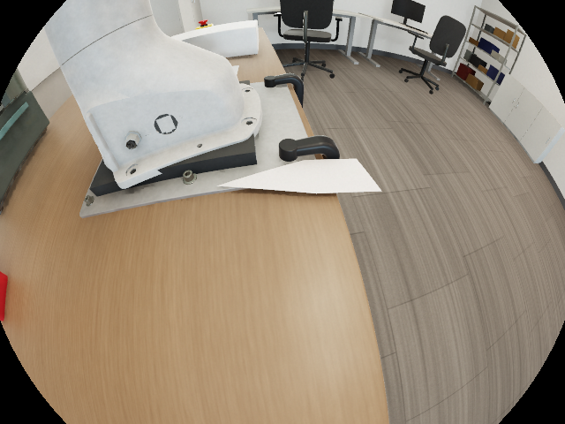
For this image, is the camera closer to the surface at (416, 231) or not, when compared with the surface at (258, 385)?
no

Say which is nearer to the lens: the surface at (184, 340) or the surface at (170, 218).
the surface at (184, 340)

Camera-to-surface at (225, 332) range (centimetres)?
12.4 centimeters

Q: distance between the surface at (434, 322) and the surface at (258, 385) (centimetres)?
104.2 centimeters

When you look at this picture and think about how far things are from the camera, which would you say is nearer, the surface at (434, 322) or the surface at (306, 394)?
the surface at (306, 394)

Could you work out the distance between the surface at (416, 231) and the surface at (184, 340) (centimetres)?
115.4 centimeters

